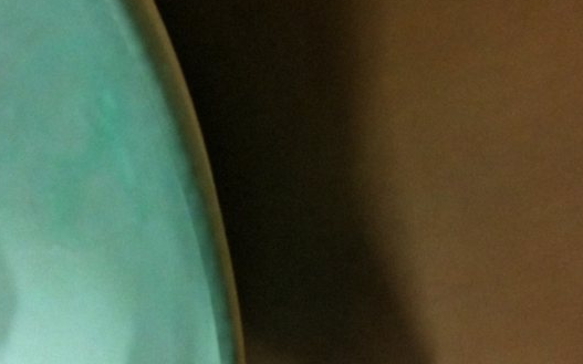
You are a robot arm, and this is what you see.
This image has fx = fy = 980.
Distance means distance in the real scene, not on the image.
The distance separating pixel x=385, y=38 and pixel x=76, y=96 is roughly 0.031m.
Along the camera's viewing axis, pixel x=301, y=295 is 0.107m out.
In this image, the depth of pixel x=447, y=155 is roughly 0.095m.
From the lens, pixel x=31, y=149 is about 0.102m away.
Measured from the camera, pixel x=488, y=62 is 0.090m away.
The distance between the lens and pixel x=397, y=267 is 0.103m.
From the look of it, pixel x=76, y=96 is 0.098m from the camera.
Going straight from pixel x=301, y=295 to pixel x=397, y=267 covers 0.012m.
